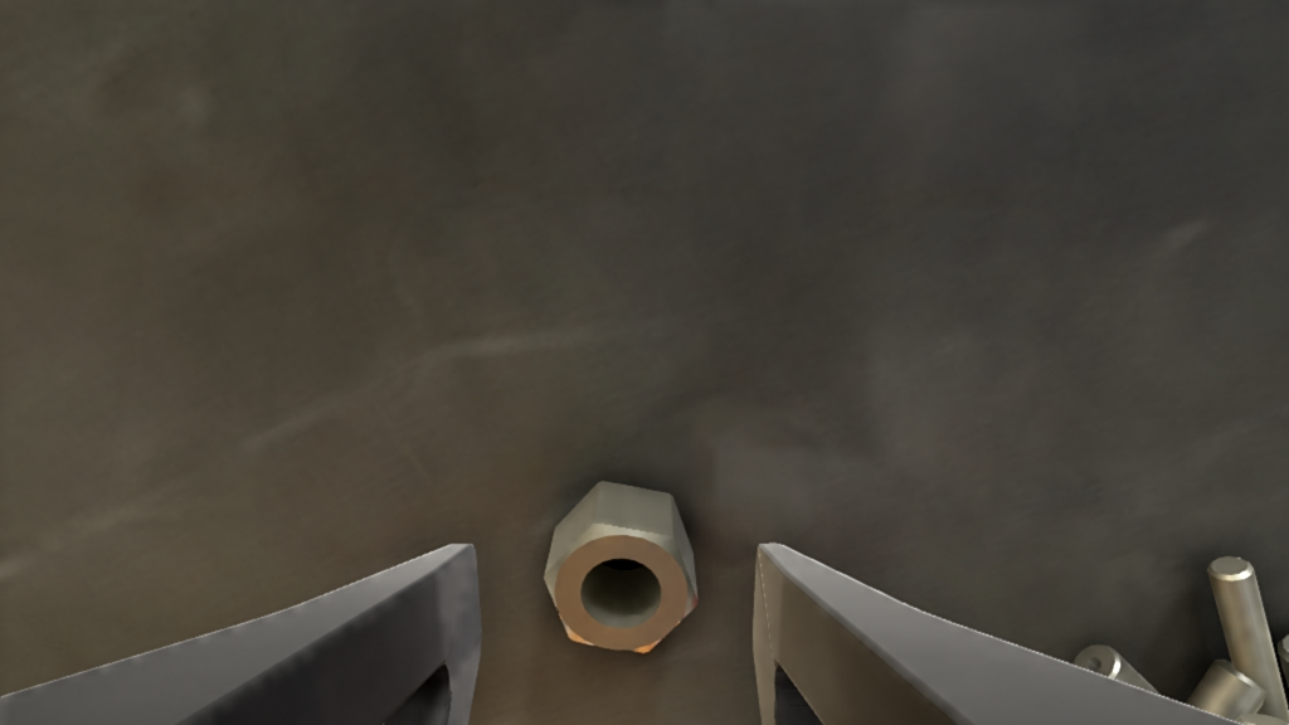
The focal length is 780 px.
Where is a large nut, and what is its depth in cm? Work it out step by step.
Pixel: (606, 608)
Opposite edges: (609, 648), (640, 488)
Size in the image = √((640 − 609)² + (648 − 488)²) = 163 px
True size ≈ 2.1 cm
Distance from the camera = focal length × true size / size in the image = 780 × 2.1 / 163 = 10.0 cm
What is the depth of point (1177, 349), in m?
0.102
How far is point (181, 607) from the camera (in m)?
0.115
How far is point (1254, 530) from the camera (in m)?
0.110
